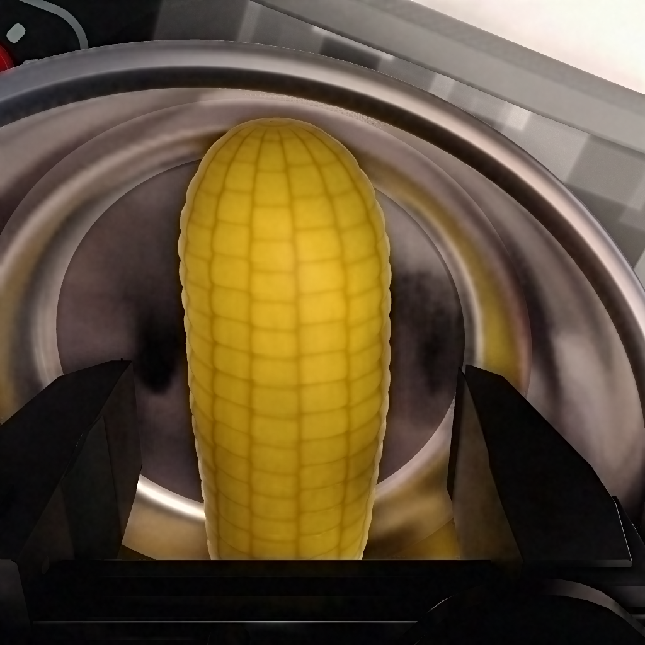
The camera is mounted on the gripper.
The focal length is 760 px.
(1) What is the distance between the camera and the yellow corn at 279,191? Reply in plain English.
Solution: From the viewpoint of this photo, the yellow corn at 279,191 is 3.8 inches away.
(2) Less than 8 inches from the camera: is that where point 209,637 is? Answer yes or no.
Solution: Yes
(3) What is the depth value of point 151,463? Reply in plain English.
Solution: Measured from the camera, point 151,463 is 6.0 inches away.
(4) Quick one: depth of point 509,68? Reply in plain English.
Solution: In this image, the depth of point 509,68 is roughly 4.7 inches.
(5) What's nearer the camera in this picture, point 128,419 or point 629,372? Reply in plain English.
Solution: From the camera's viewpoint, the closer of point 128,419 and point 629,372 is point 629,372.
(6) Find the distance between point 561,521 and the camera. Reply in plain English.
Solution: The range from the camera to point 561,521 is 3.4 inches.
(7) How far from the camera would you say point 410,307 is? Reply in plain English.
Solution: In camera coordinates, point 410,307 has a depth of 5.4 inches.
(8) How far do you reckon point 561,521 is from the yellow corn at 279,191? Reply in plain English.
Solution: The distance of point 561,521 from the yellow corn at 279,191 is about 2.0 inches.
